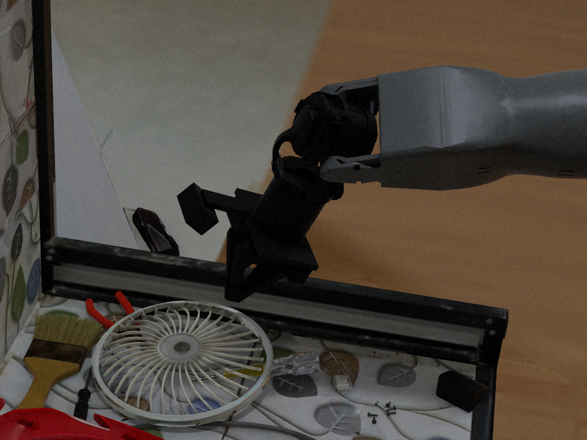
### Where along the depth axis is the surface at (574, 116), counting from the camera? A rough figure will do.
1.2 m

### Looking at this photo, what's the depth of the paint brush @ (60, 334)? A rough figure will do.
1.4 m

### how far between the small red handled pliers @ (91, 309) and the gray cable @ (219, 423)
A rough figure will do.
0.2 m

### For this image, determine the depth of the surface at (127, 317). A rough figure will do.
1.4 m

